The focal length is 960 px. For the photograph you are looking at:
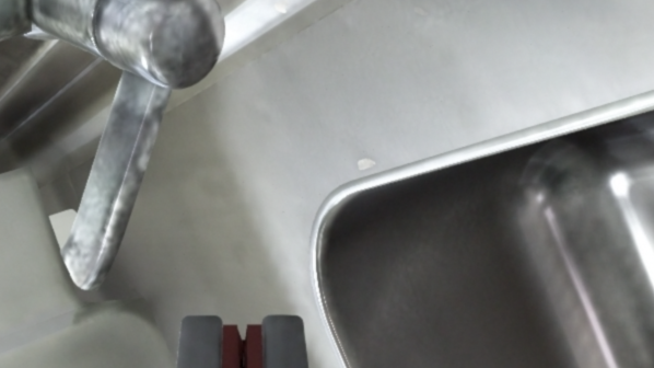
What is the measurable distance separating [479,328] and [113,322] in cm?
20.9

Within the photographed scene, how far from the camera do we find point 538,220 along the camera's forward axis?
437 mm

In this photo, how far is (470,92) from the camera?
277 millimetres

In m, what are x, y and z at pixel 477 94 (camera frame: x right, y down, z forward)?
(0.042, -0.025, 0.275)

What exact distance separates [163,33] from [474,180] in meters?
0.240

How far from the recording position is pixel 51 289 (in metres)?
0.519

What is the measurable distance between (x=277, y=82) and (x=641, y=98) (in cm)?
15.0

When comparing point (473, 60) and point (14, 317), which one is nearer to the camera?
point (473, 60)

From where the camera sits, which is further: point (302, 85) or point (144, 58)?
point (302, 85)

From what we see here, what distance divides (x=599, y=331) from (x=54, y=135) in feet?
1.015

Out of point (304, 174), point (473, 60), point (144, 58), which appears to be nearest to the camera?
point (144, 58)

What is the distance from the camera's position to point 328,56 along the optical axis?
0.322 meters

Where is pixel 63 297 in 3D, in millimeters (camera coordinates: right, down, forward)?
(-146, 63, 522)

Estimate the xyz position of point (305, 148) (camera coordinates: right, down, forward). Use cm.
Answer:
(-0.8, -1.3, 35.2)

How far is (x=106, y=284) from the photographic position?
1.887ft

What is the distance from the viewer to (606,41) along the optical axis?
0.774ft

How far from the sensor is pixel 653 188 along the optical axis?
0.408 m

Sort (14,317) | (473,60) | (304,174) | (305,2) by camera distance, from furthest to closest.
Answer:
(14,317) > (304,174) > (305,2) > (473,60)

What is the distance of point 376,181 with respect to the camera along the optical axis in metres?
0.326

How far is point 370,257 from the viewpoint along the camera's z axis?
1.289ft

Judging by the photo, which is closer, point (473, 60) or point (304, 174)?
point (473, 60)

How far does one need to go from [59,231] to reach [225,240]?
174 millimetres

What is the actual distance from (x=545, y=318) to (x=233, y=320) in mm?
142
